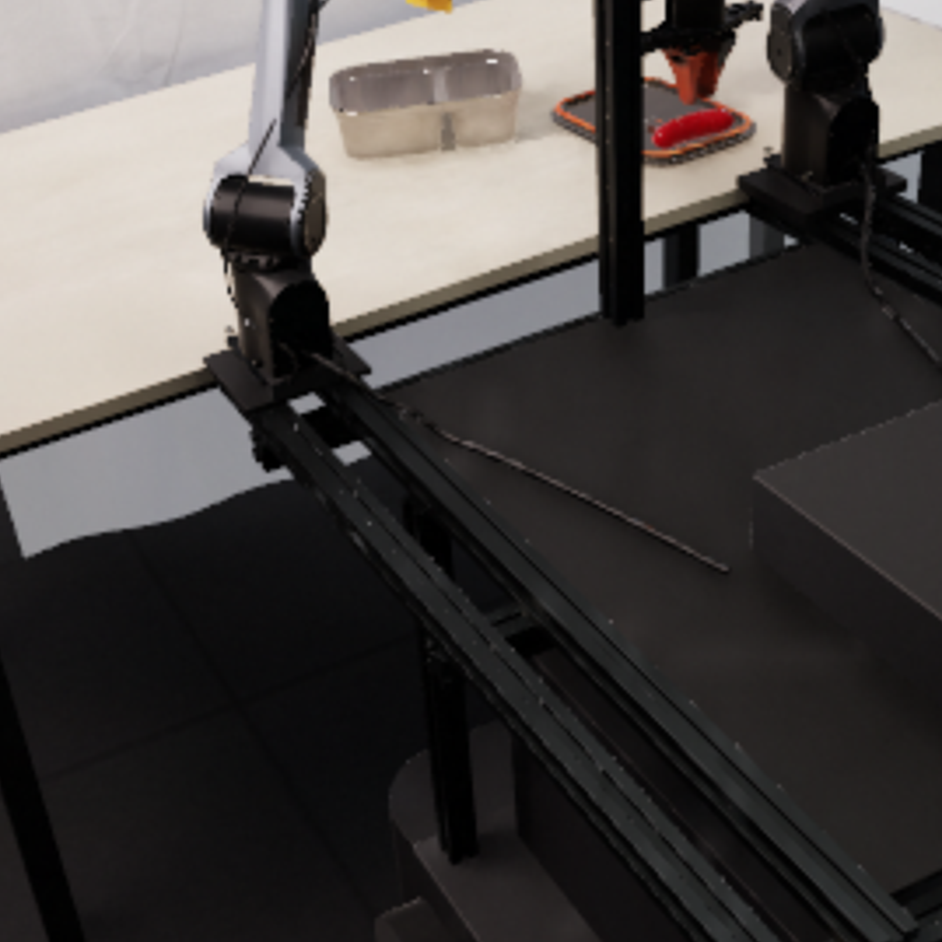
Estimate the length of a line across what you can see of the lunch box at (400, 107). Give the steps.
Physical size ~ 20.8 cm
Opposite edges: (334, 115), (521, 93)
Size in pixels = sqrt((521 - 334)**2 + (115 - 93)**2) = 188 px
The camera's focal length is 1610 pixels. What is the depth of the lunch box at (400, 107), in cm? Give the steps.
Distance from the camera = focal length * physical size / size in pixels = 1610 * 20.8 / 188 = 178.1 cm
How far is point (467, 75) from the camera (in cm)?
191.5
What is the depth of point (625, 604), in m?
1.173
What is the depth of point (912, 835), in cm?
96.5
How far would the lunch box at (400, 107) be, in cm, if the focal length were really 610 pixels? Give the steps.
Distance from the camera = focal length * physical size / size in pixels = 610 * 20.8 / 188 = 67.5 cm
